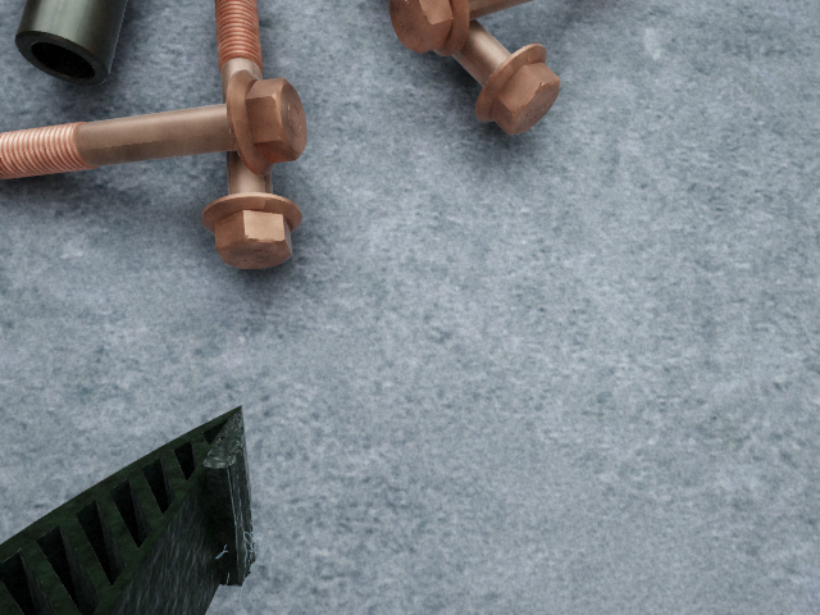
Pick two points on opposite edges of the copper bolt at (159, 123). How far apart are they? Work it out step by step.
True span ~ 5.3 cm
Opposite edges: (59, 125), (306, 121)
Span in the image = sqrt((306 - 59)**2 + (125 - 121)**2) = 247 px
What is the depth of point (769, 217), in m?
0.129
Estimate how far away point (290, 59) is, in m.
0.135
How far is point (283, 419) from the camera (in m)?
0.116
